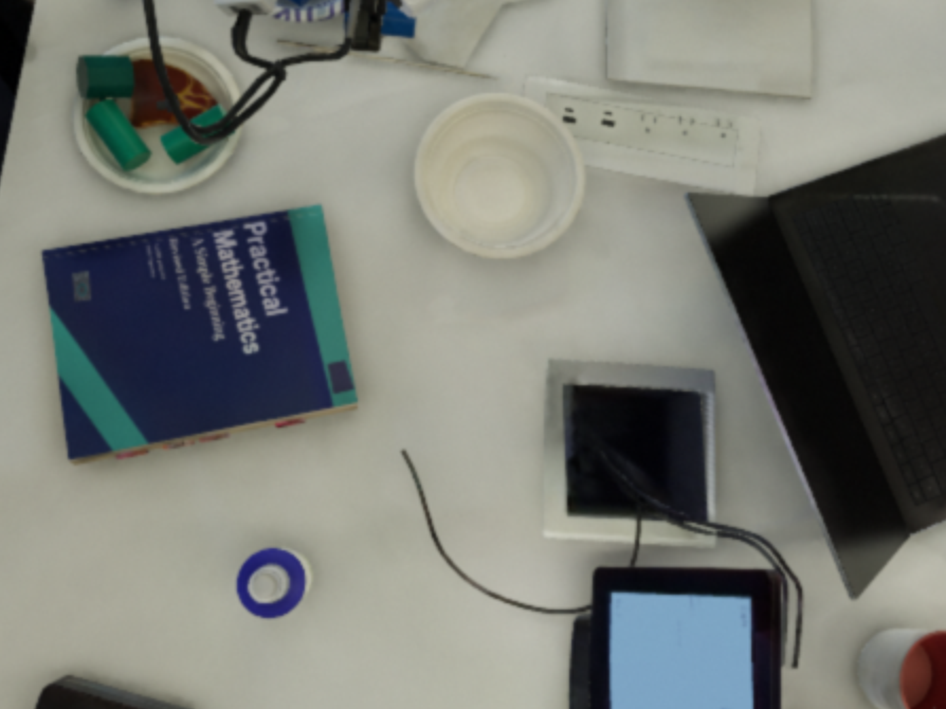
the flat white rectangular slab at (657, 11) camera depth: 1233 mm
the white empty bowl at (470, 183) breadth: 154 mm
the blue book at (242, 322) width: 237 mm
